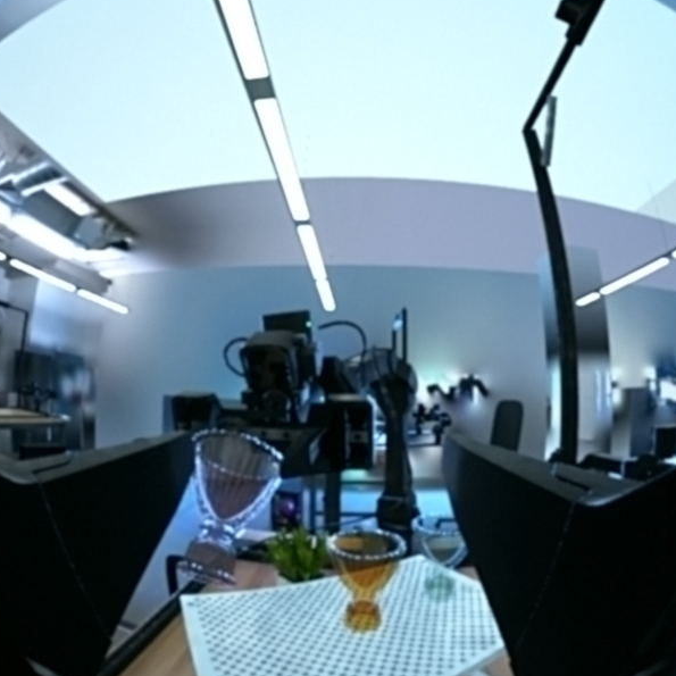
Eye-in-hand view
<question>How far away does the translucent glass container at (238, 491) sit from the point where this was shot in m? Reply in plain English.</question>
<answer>The translucent glass container at (238, 491) lies at roughly 0.201 m from the camera.</answer>
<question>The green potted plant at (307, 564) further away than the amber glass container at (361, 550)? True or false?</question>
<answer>true</answer>
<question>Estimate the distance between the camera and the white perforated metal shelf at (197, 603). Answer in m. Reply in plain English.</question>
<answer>The depth at the white perforated metal shelf at (197, 603) is 0.281 m.</answer>
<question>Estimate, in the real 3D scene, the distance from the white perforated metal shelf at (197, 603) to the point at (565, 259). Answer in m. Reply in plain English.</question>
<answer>The white perforated metal shelf at (197, 603) and the point at (565, 259) are 0.909 m apart.</answer>
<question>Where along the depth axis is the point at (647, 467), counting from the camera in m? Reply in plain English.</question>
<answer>The distance between the lens and the point at (647, 467) is 0.513 m.</answer>
